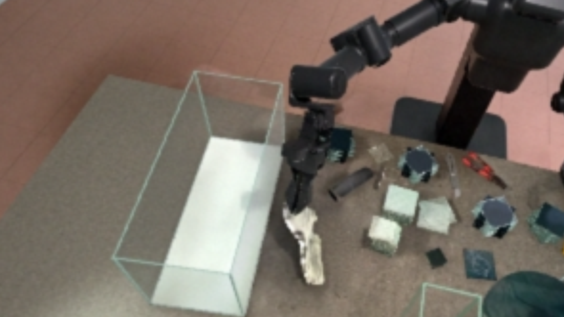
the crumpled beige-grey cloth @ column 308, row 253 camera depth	4.0 feet
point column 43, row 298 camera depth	4.1 feet
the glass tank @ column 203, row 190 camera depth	4.7 feet
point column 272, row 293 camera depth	4.1 feet
